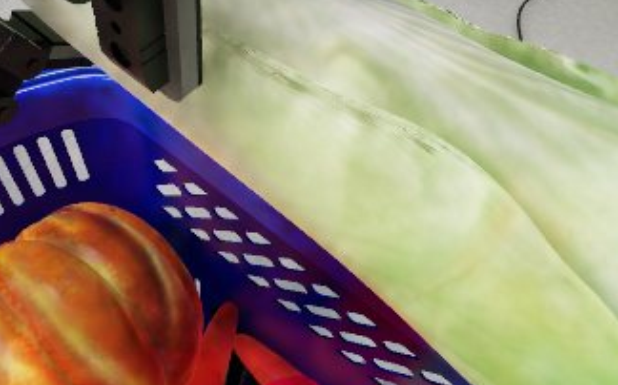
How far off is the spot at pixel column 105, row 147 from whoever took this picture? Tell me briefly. The distance between the lens and the spot at pixel column 105, row 147 is 18 inches.
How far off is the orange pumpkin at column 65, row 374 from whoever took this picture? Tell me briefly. The distance between the lens and the orange pumpkin at column 65, row 374 is 15 inches.
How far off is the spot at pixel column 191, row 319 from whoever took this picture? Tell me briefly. The distance between the lens and the spot at pixel column 191, row 319 is 17 inches.
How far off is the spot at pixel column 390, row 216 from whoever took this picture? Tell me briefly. The distance between the lens and the spot at pixel column 390, row 216 is 6 inches.
